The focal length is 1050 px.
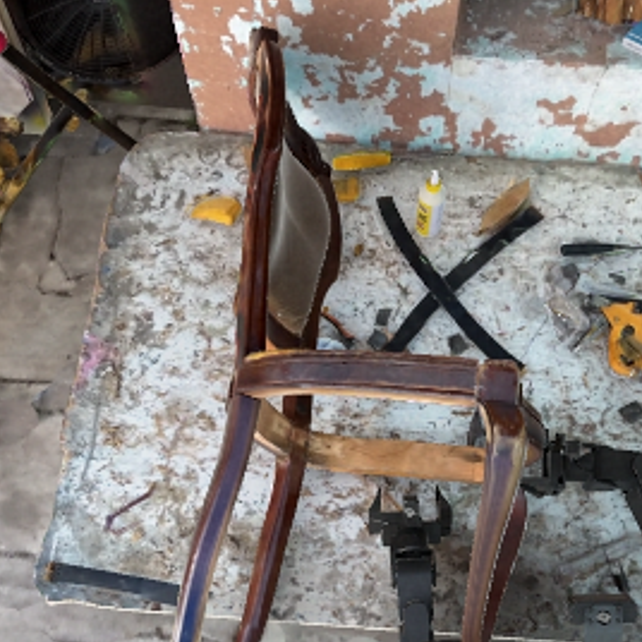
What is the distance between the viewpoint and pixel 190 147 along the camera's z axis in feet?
7.68

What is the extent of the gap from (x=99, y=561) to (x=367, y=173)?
3.218ft

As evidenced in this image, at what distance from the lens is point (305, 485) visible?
199.7cm

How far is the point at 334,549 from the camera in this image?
1941mm

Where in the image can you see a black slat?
(80,578)

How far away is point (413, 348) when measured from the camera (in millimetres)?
2111

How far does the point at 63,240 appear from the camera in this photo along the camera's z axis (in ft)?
10.21

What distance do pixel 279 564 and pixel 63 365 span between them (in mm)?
1280

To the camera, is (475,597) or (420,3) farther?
(420,3)

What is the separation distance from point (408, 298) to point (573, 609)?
0.91 metres

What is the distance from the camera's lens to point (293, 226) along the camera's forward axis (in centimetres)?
197.4

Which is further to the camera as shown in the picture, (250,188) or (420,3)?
(420,3)

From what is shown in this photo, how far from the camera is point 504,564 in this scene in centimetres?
183.0

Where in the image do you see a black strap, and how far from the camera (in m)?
[408,250], 2.202 m

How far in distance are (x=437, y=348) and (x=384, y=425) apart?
0.20 m

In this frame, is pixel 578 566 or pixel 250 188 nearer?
pixel 250 188

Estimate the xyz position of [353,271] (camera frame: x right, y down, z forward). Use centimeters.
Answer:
(6.8, -10.1, 219.1)

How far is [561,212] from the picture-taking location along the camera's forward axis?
2.24 m

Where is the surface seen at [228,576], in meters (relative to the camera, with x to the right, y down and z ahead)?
(-0.168, 0.468, 1.928)
